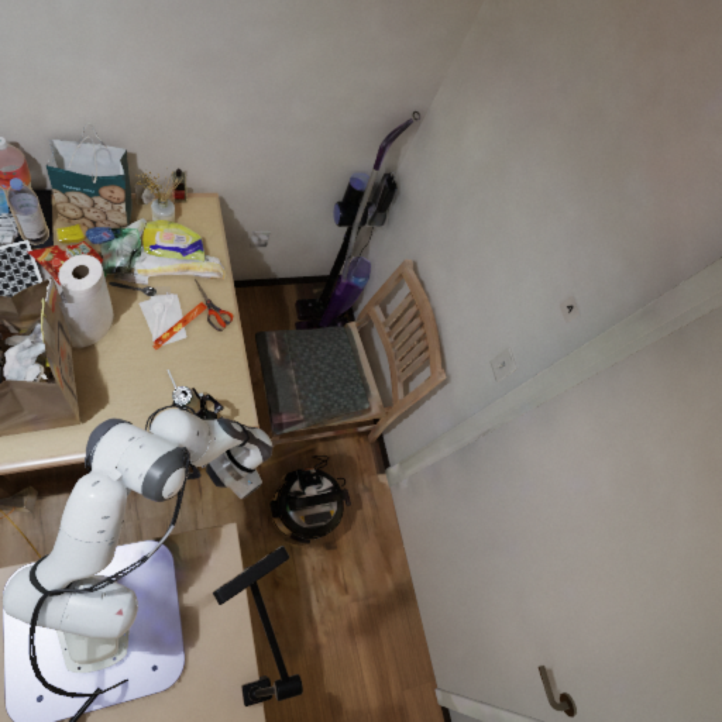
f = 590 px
Question: Not the length, the width: how wide is the paper towel roll?
Answer: 14 centimeters

Question: If I drew a straight line from the wooden chair at (372,412) to the paper towel roll at (95,315), how long would it be?
Answer: 109 centimeters

Question: If you stretched a string from the brown paper bag at (16,412) straight to the paper bag at (93,192), how long would it be?
Answer: 71 centimeters

